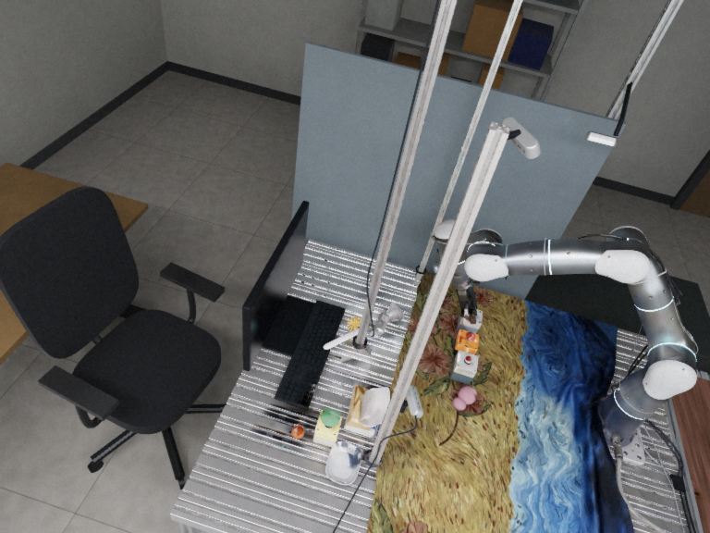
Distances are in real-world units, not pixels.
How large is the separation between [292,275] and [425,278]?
1.962 feet

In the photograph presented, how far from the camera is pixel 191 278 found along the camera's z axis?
203.0 centimetres

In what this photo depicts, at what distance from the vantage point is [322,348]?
5.873ft

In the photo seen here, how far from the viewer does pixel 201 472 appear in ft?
4.756

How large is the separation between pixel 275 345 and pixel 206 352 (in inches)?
16.52

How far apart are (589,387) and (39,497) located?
2.183m

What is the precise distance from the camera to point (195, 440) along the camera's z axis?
7.461 ft

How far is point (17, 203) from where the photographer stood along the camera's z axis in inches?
83.91

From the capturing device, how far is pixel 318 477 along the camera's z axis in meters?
1.488

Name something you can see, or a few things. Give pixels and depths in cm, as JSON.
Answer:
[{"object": "black keyboard", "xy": [310, 351], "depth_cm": 177.3}, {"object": "monitor", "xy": [287, 318], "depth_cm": 187.6}, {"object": "grey button box", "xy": [465, 366], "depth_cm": 175.2}, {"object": "white dish", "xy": [346, 452], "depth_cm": 155.0}, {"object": "yellow-topped button box", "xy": [321, 436], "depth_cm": 152.6}]

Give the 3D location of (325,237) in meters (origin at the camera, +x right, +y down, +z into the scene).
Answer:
(-0.128, -0.128, 2.225)

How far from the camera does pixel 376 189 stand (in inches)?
78.39

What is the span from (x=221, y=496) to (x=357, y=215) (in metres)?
1.164

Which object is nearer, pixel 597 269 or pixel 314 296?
pixel 597 269

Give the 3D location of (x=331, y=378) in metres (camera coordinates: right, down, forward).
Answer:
(-0.081, 0.383, 1.736)

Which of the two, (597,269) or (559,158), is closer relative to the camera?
(597,269)

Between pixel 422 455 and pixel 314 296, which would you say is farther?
pixel 314 296

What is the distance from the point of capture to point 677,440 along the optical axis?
5.830ft
